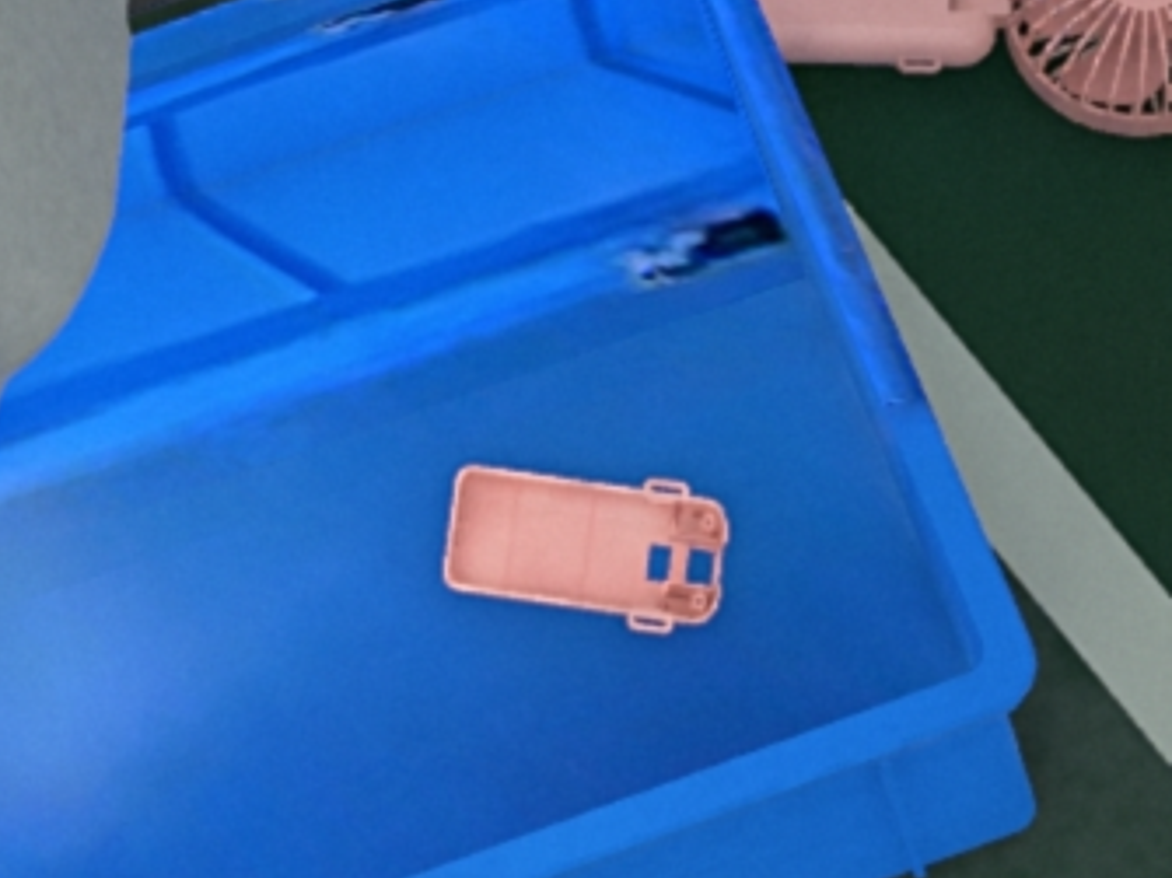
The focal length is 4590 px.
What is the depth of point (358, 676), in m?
1.49
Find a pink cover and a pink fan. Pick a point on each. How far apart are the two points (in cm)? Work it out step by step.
Pink cover: pixel (533, 519), depth ~ 150.2 cm
Pink fan: pixel (837, 15), depth ~ 155.1 cm
Offset across the image ~ 20.1 cm
Depth offset = 155.1 - 150.2 = 4.9 cm
Straight-line distance = sqrt(offset across the image**2 + depth offset**2) = sqrt(20.1**2 + 4.9**2) = 20.7 cm
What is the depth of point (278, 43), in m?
1.48
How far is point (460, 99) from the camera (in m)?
1.54
